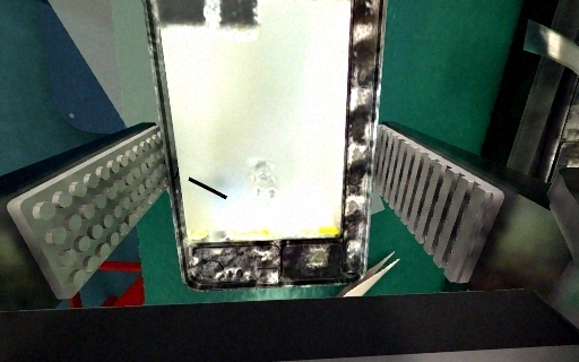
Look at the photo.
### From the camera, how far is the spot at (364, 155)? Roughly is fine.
about 9 centimetres

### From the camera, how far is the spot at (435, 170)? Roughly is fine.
about 6 centimetres

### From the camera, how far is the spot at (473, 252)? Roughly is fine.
about 5 centimetres

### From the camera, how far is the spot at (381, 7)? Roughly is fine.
about 8 centimetres

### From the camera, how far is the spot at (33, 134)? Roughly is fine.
about 86 centimetres

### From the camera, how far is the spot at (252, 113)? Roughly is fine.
about 8 centimetres

